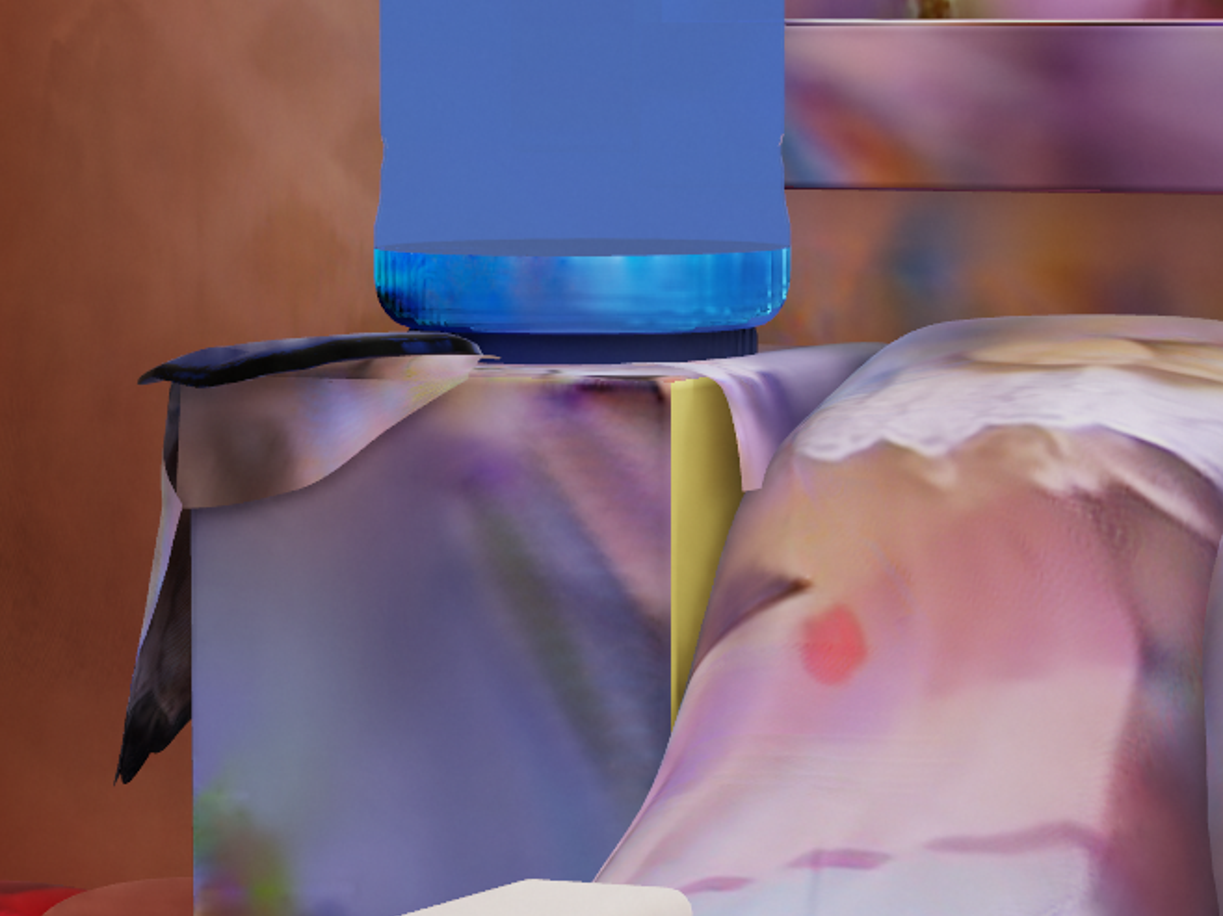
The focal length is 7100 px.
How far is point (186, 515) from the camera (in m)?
3.471
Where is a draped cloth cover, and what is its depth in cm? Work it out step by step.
Position in the image: (244, 459)
Endpoints: (312, 377), (322, 477)
Apparent size = √((322 − 312)² + (477 − 377)²) = 100 px
Real size ≈ 4.8 cm
Distance = focal length × real size ÷ apparent size = 7100 × 4.8 ÷ 100 = 340.8 cm
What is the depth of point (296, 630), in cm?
339.6
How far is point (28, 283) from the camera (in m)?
3.777
